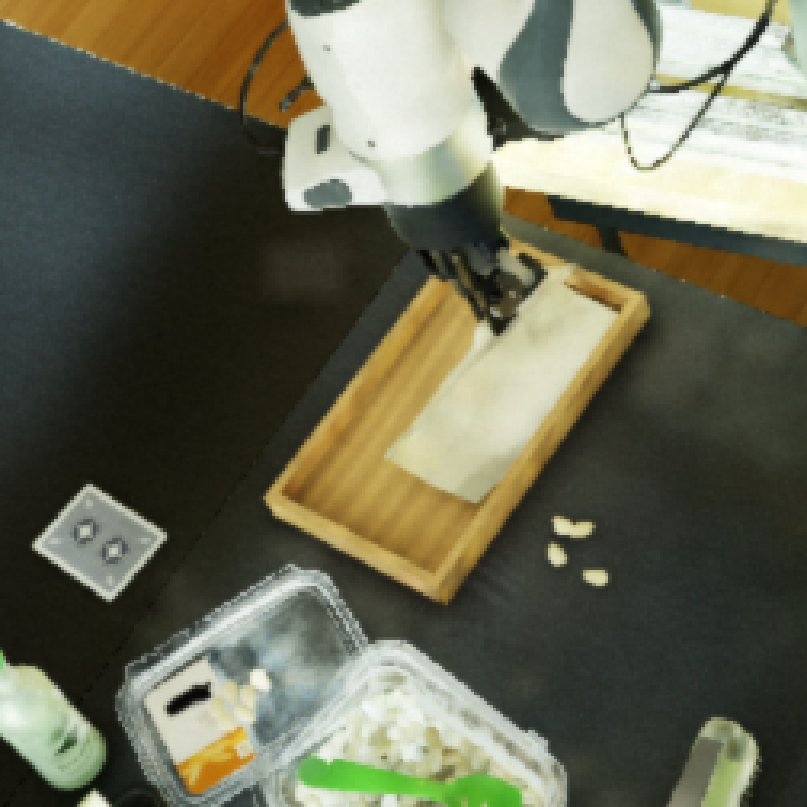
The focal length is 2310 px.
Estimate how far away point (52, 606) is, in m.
1.69
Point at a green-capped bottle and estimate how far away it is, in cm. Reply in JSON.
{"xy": [40, 725], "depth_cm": 152.3}
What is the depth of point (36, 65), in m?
2.02
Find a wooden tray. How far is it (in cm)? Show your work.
Location: (597, 353)
Edges: (437, 588), (639, 304)
Apparent span = sqrt((639 - 437)^2 + (588 - 304)^2) = 349 px
Actual span: about 25.9 cm
Depth = focal length * actual span / apparent span = 2310 * 25.9 / 349 = 171.4 cm
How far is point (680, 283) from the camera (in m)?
1.73
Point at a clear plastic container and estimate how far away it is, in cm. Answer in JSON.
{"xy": [469, 712], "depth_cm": 149.8}
